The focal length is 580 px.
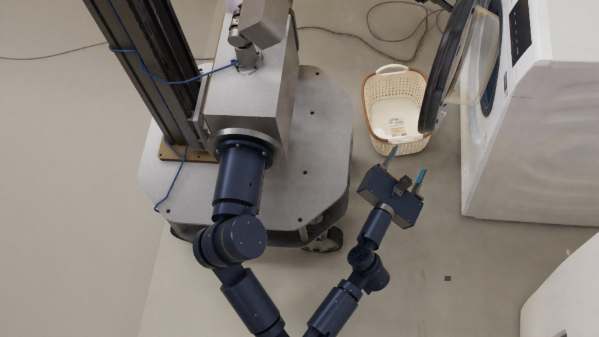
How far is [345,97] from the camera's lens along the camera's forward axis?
168.4 centimetres

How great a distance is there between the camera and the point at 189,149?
5.375 feet

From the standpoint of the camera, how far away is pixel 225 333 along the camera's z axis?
5.910 ft

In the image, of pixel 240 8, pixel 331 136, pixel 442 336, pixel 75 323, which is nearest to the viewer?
pixel 240 8

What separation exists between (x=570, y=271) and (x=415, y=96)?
3.237 ft

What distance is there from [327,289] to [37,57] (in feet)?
5.102

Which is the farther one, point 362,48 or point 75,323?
point 362,48

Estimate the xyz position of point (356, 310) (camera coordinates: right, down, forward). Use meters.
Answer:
(0.178, 0.442, 1.794)

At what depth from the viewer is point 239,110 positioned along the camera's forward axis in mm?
1267

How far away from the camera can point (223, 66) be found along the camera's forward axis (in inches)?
52.29

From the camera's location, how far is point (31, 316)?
189.1cm

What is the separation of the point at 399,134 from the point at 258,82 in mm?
879

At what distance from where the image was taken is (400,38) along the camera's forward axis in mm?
2260

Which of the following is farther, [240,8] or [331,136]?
[331,136]

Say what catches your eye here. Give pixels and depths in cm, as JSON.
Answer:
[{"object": "cream laundry basket", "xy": [398, 109], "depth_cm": 210.0}]

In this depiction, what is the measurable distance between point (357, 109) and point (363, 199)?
0.367 metres

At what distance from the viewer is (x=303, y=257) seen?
1889mm

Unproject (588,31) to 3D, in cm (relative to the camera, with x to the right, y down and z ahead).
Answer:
(58.1, -27.6, 115.9)
